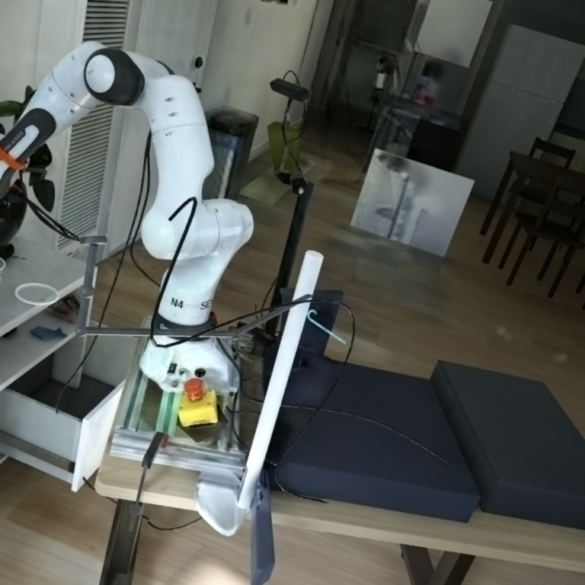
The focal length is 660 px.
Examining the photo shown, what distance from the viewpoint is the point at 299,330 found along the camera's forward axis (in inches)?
41.36

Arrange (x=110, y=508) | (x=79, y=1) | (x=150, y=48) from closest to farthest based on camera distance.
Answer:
(x=110, y=508) < (x=79, y=1) < (x=150, y=48)

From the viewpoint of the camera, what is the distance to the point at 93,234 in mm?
2919

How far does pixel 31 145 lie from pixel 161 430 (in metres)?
0.645

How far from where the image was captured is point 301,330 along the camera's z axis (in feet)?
3.458

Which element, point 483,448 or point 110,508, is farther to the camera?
point 110,508

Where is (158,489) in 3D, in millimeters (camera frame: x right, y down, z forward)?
(-243, 358, 1205)

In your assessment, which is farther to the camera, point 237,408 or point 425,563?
point 425,563

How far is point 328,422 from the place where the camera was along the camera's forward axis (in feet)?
4.628

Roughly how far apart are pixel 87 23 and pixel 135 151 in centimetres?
116.4

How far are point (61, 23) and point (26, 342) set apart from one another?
3.629 feet

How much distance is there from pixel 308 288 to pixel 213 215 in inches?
13.81

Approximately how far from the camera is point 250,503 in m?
1.204

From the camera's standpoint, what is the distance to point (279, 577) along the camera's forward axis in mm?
2004

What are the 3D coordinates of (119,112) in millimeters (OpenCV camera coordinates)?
(-814, -850, 3127)

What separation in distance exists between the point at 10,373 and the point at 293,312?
1174 millimetres

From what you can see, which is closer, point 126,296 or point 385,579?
point 385,579

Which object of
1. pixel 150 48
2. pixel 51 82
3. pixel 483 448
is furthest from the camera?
pixel 150 48

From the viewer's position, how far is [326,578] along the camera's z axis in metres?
2.049

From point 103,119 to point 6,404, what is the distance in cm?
125.7

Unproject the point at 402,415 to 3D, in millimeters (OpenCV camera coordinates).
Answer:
(252, 281, 1515)

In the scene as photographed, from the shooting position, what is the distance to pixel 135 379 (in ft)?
4.622

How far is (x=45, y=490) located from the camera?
2059 mm
